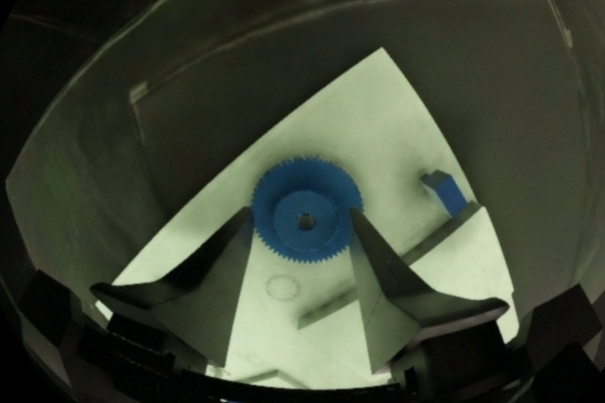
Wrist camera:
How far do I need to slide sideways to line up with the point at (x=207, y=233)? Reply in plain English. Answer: Maybe 0.063 m left.
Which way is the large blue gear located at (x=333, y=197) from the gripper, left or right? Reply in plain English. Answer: Going by the photo, right.
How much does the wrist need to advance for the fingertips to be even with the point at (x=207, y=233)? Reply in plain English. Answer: 0.012 m forward.
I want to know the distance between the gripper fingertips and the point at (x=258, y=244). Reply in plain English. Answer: The fingertips are 0.046 m from the point at (x=258, y=244).
